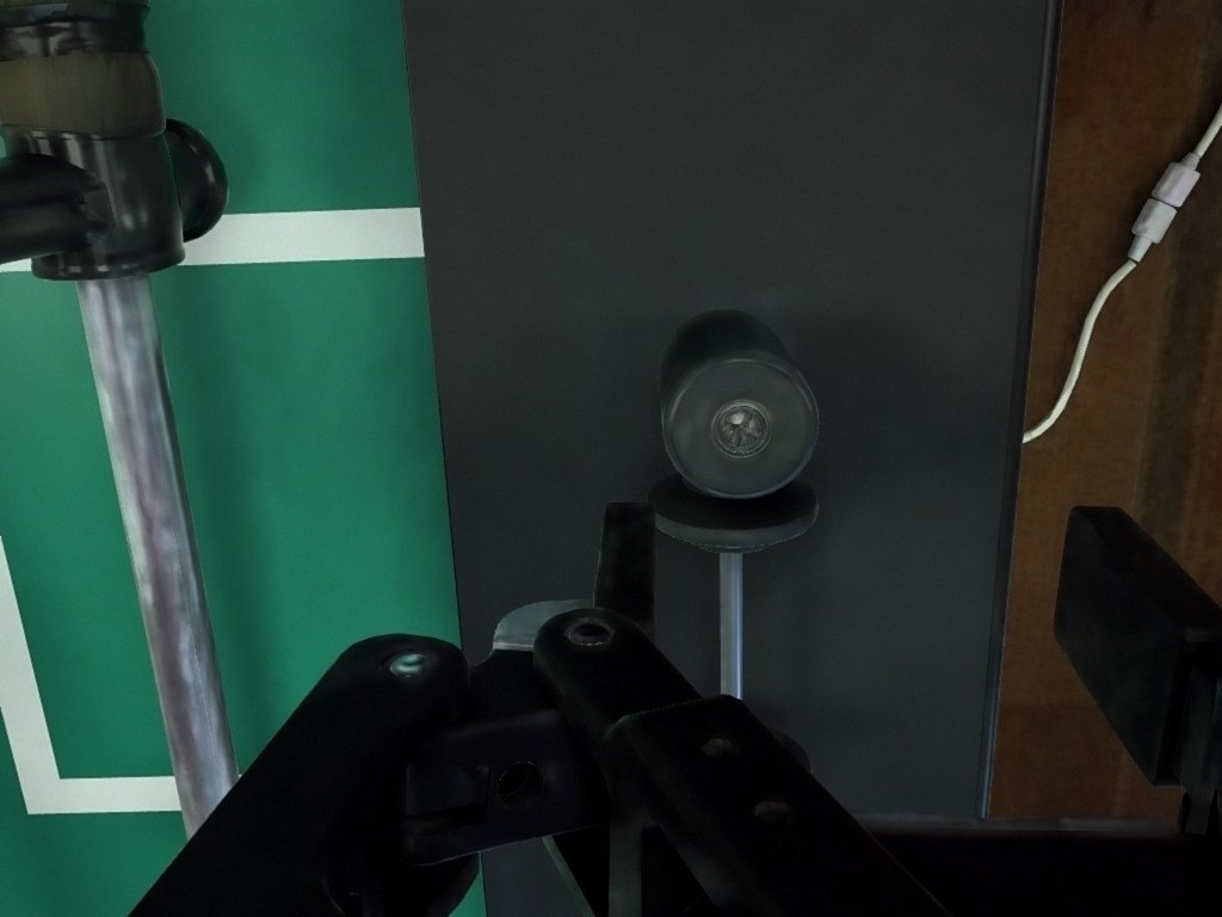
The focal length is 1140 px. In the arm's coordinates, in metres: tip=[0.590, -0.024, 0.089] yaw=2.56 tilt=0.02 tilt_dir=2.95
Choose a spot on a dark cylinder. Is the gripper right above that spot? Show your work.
Dark cylinder: at (733, 426)
Spot straight below the gripper: (795, 425)
Gap right in the image ~ -0.015 m
Gap up in the image ~ 0.010 m
Image right, in the arm's axes = (cos(yaw), sin(yaw)) = (cos(2.56), sin(2.56)) = (-0.836, 0.549)
Image up, in the arm's axes = (-sin(yaw), cos(yaw)) = (-0.549, -0.836)
Move = gap right * image right + gap up * image up = -0.015 * (-0.836, 0.549) + 0.010 * (-0.549, -0.836) = (0.007, -0.017) m
Target = tip + move = (0.590, -0.024) + (0.007, -0.017) = (0.597, -0.041) m
Length of the move = sqrt(0.007**2 + (-0.017)**2) = 0.018 m
Lined up (within 0.02 m)? 0.018 < 0.02, so yes
